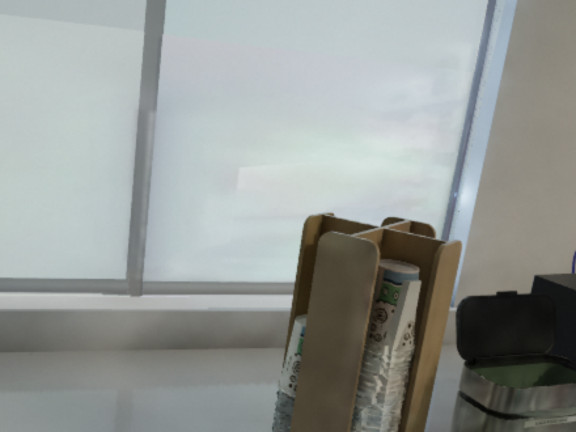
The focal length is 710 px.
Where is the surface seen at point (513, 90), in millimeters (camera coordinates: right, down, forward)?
(565, -312, 1894)

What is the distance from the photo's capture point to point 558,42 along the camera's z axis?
1.911 m

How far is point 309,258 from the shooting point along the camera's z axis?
111.4 centimetres

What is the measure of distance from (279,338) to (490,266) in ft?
2.084

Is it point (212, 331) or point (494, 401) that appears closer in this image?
point (494, 401)

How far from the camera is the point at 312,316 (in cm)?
102.1

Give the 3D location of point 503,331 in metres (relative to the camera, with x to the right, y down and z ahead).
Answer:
(0.383, 0.210, 1.309)

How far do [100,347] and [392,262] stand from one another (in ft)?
2.777

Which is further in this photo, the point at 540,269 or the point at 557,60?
the point at 540,269

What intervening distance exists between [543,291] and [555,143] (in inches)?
24.98

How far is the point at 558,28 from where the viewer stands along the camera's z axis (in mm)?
1901

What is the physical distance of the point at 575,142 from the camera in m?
2.007

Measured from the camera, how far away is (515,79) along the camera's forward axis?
188.7cm

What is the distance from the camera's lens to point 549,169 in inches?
78.56

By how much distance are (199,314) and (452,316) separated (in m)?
0.715

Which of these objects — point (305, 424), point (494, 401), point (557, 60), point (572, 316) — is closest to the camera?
point (305, 424)

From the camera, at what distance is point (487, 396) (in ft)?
3.887
